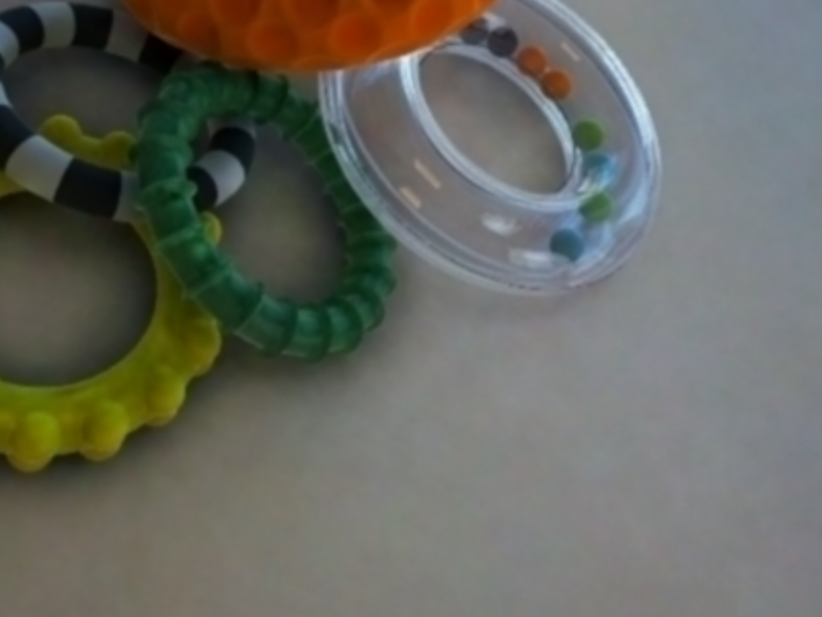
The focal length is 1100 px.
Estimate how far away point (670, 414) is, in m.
0.240
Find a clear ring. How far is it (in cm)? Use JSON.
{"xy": [360, 110], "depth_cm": 21.6}
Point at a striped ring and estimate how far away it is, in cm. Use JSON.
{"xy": [42, 25], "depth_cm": 22.1}
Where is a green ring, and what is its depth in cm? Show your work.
Location: (173, 214)
Edge pixels: (177, 72), (331, 351)
Apparent size = sqrt((331 - 177)^2 + (351 - 72)^2) = 319 px
Real size: about 6.0 cm
Depth = focal length * real size / apparent size = 1100 * 6.0 / 319 = 20.7 cm
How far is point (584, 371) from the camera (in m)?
0.239
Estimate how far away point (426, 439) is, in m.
0.219
